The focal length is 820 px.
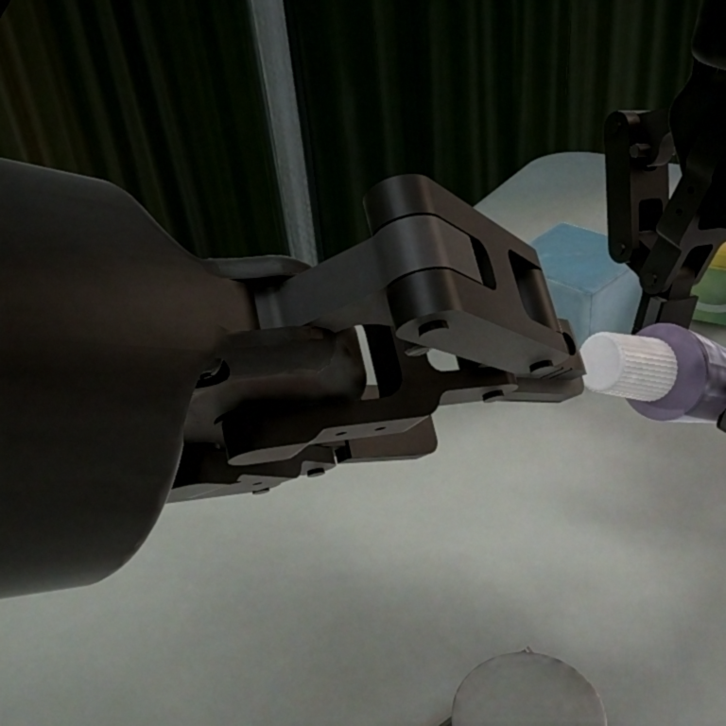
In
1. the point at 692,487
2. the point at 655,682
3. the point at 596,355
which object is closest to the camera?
the point at 596,355

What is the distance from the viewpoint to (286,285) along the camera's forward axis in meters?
0.141

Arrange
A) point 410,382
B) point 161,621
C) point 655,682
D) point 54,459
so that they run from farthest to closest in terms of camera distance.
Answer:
point 161,621 > point 655,682 > point 410,382 > point 54,459

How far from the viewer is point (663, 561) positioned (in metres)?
0.405

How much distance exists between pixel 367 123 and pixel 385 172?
0.062 metres

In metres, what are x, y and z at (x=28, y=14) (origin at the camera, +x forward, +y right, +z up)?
(0.578, -0.237, 0.247)

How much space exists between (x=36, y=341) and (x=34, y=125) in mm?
551

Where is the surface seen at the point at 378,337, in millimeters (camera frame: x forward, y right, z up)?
(179, 3, 5)

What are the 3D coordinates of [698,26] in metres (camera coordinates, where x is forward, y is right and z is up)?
(0.268, 0.110, 0.110)

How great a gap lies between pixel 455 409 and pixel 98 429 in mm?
415

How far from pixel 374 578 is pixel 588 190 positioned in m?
0.491

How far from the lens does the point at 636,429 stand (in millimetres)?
487

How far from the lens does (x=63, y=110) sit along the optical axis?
621 millimetres

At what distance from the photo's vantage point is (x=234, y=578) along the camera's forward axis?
1.393 ft

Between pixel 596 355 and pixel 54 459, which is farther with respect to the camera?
pixel 596 355

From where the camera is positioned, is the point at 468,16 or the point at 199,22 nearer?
the point at 199,22

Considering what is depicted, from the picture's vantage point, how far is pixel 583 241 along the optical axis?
0.541 metres

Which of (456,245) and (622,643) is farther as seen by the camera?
(622,643)

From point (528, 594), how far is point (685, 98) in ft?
0.770

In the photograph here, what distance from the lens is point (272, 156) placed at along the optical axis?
90.4cm

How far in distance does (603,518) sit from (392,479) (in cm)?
11.8

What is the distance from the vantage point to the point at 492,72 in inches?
34.61

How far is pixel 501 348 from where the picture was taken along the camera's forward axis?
151 mm
